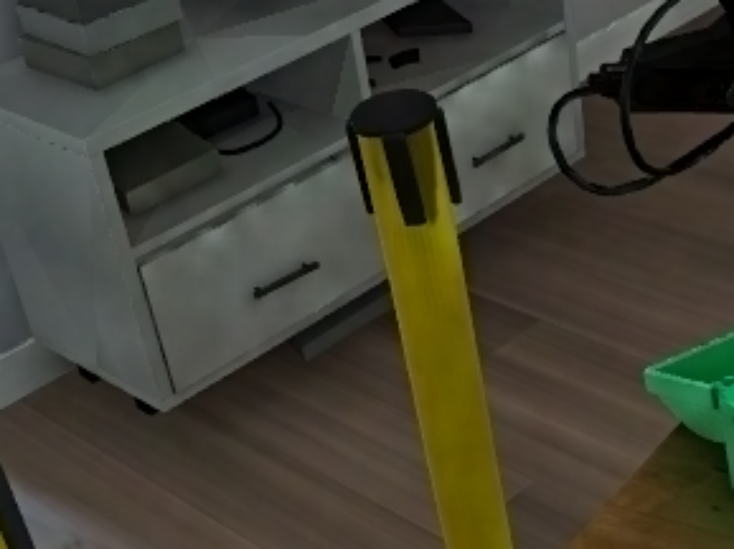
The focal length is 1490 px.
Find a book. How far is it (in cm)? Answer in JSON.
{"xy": [120, 31], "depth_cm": 228.8}
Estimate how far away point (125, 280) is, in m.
2.284
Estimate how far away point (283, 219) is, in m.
2.465
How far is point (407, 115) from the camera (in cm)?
113.2
